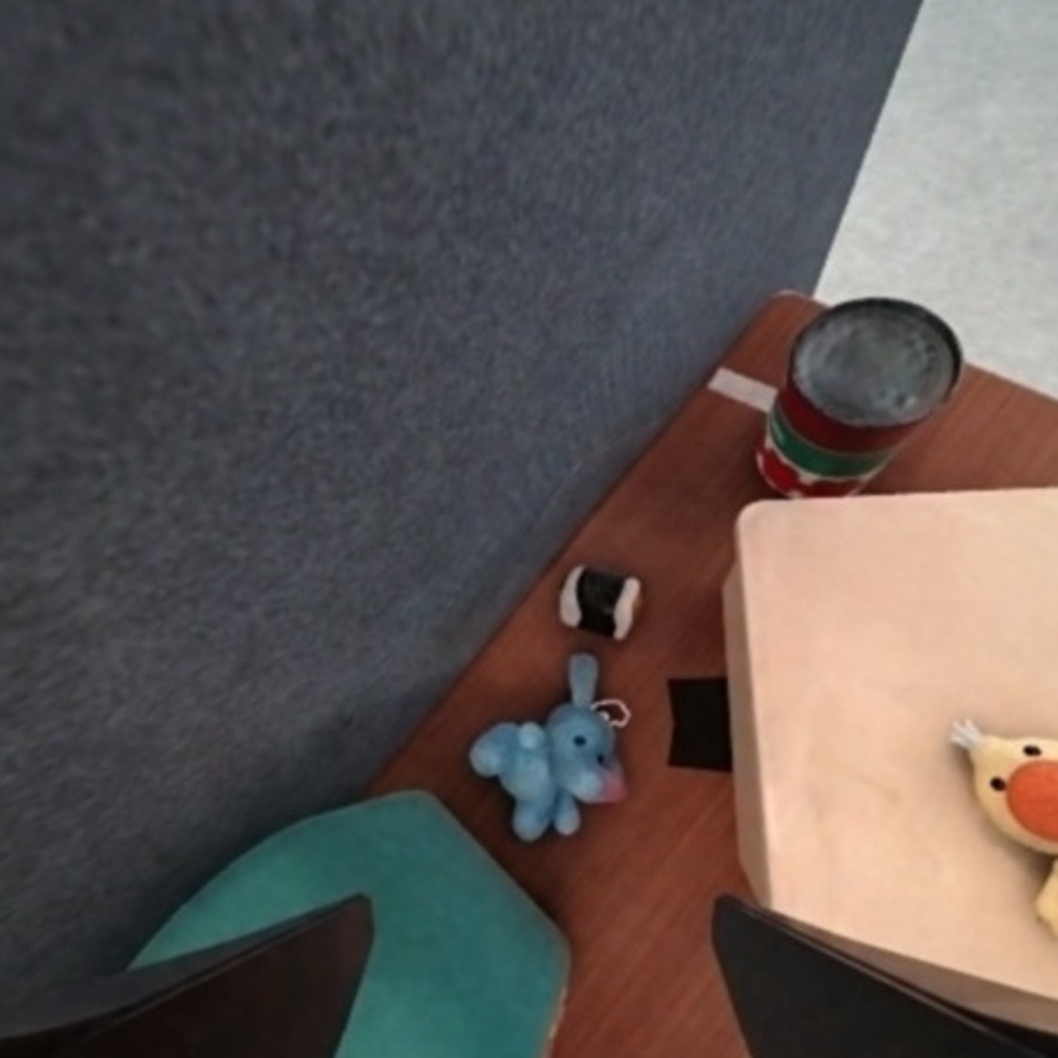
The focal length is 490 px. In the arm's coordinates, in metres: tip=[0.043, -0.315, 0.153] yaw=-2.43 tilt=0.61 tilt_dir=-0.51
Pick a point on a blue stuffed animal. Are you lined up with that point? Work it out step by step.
Blue stuffed animal: pixel (554, 766)
Spot straight below the gripper: (613, 787)
Gap right in the image: about -0.024 m
Gap up in the image: about 0.012 m
Image right, in the arm's axes = (cos(yaw), sin(yaw)) = (cos(-2.43), sin(-2.43)) = (-0.757, -0.653)
Image up, in the arm's axes = (-sin(yaw), cos(yaw)) = (0.653, -0.757)
Move = gap right * image right + gap up * image up = -0.024 * (-0.757, -0.653) + 0.012 * (0.653, -0.757) = (0.026, 0.007) m
New position = tip + move = (0.043, -0.315) + (0.026, 0.007) = (0.069, -0.308) m
Length of the move = sqrt(0.026^2 + 0.007^2) = 0.027 m
Lined up (within 0.02 m)? 0.027 >= 0.02, so no
